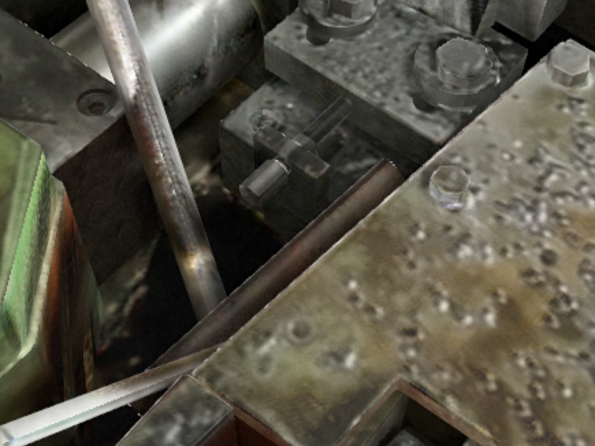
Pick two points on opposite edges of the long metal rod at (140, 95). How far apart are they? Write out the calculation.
Real span ~ 1.6 cm
Opposite edges: (121, 102), (157, 90)
Span in the image = sqrt((157 - 121)**2 + (102 - 90)**2) = 38 px
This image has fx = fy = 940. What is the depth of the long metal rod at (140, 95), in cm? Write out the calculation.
Distance from the camera = focal length * real span / span in the image = 940 * 1.6 / 38 = 39.6 cm
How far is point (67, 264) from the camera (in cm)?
41.0
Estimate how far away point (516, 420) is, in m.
0.362
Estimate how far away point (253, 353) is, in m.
0.364
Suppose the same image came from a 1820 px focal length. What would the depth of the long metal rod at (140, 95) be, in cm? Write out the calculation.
Distance from the camera = focal length * real span / span in the image = 1820 * 1.6 / 38 = 76.6 cm
